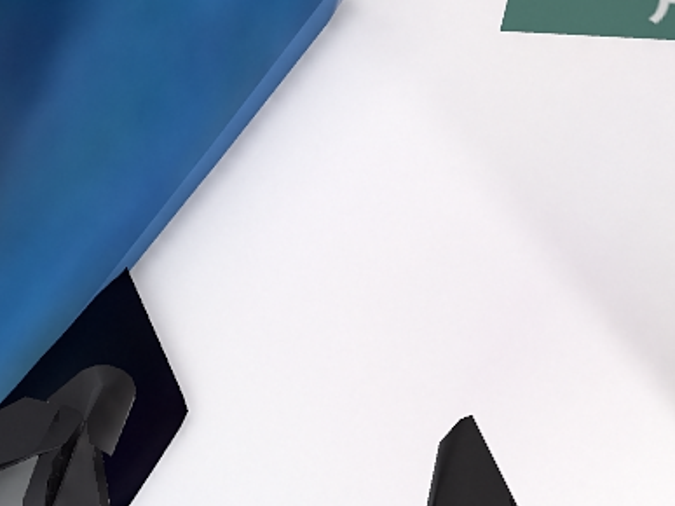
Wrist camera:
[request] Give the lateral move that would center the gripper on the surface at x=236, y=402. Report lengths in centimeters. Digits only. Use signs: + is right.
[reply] -1.3
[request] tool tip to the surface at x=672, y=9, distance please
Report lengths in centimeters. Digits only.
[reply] 32.8
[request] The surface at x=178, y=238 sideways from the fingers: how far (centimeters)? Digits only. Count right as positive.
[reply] -3.8
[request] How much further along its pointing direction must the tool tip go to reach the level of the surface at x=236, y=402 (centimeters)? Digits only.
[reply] 12.7
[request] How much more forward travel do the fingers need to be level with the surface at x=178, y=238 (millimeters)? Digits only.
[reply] 189
